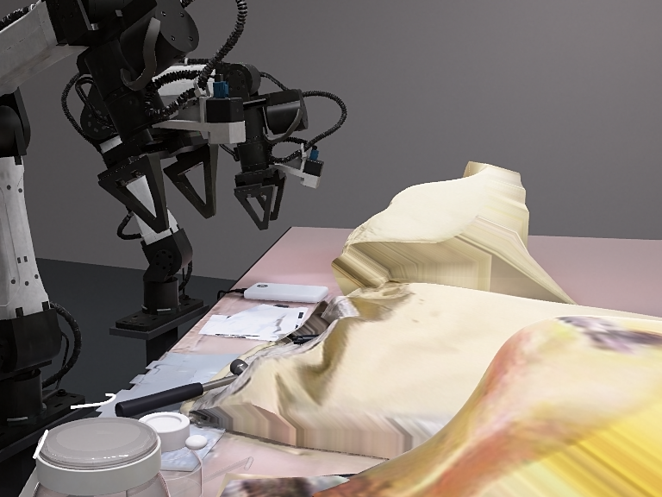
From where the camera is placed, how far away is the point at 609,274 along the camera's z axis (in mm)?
2100

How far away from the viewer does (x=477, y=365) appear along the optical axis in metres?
1.171

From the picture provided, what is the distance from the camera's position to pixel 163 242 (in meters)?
1.657

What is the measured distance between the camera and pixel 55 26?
3.296ft

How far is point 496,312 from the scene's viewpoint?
1303 mm

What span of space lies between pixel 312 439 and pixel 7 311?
40.0 cm

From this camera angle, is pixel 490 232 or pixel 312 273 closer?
pixel 490 232

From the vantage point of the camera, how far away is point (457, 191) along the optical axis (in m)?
1.513

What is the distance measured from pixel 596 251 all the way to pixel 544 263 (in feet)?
0.729

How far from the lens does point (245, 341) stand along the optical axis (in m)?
1.577

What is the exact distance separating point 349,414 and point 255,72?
2.348 feet

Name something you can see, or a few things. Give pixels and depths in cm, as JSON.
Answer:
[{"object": "white sheet", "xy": [281, 322], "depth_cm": 166.8}, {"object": "white power bank", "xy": [274, 289], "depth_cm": 186.0}, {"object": "large beige sack", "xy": [495, 215], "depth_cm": 148.2}]

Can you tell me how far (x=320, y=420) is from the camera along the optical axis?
3.728ft

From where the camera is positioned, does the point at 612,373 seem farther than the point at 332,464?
No

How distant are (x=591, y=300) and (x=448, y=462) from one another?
137.7 cm

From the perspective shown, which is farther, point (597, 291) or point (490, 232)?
point (597, 291)

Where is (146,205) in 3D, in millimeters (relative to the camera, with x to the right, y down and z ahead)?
(-326, -75, 1659)

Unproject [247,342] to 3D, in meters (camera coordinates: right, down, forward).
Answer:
(-0.139, 0.156, 1.573)
